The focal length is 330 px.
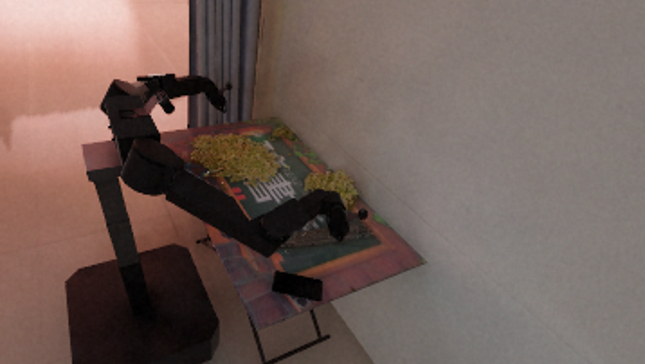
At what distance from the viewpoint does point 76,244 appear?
5.899ft

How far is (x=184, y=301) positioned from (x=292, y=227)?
2.901ft

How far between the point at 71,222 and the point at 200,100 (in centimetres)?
119.7

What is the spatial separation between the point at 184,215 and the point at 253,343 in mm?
1059

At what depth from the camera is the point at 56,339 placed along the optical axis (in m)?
1.338

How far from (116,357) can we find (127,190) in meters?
1.456

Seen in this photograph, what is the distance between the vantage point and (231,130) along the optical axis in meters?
1.795

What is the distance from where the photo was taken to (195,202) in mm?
815

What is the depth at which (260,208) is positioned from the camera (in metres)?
1.341

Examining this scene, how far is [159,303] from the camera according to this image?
1.382 metres

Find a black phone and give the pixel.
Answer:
[287,283]

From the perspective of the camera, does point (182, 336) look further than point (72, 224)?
No

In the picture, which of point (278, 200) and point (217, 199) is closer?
point (217, 199)

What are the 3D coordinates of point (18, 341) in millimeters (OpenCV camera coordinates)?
(-1456, 764, 1283)

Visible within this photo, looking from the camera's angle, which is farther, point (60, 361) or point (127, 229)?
point (60, 361)

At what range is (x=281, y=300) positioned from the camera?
1013 mm

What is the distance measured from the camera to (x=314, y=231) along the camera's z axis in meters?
1.298

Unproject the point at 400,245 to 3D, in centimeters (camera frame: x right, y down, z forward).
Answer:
(28.8, 25.7, 134.4)
